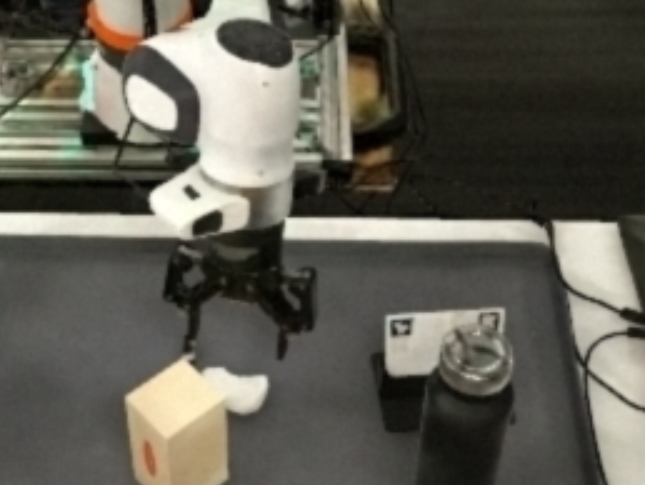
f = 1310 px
est. distance point (546, 133) to the wooden box at (163, 426) - 1.78m.
the wooden box at (163, 426)-to-point (388, 226) depth gap - 0.37m.
straight-line distance point (558, 31) to point (388, 226) - 1.63m.
foreground pick, point (201, 436) vs point (546, 133) - Point (201, 436).
point (558, 31) distance from lens - 3.05m.
